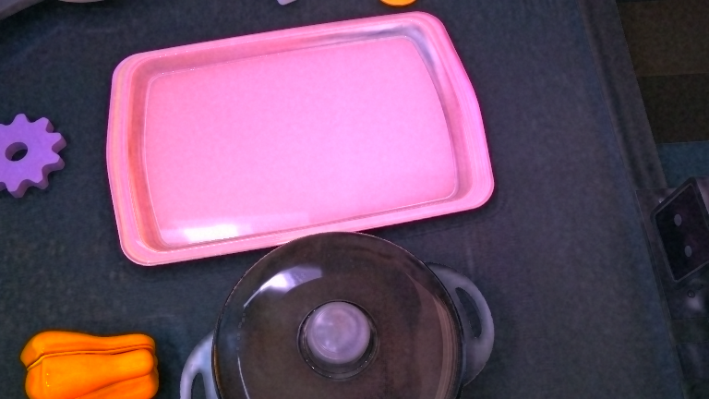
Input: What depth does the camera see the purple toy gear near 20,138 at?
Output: 16.6 inches.
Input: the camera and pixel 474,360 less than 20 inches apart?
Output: Yes.
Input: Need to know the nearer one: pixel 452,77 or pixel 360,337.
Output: Pixel 360,337.
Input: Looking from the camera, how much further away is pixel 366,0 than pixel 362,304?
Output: 6.7 inches.
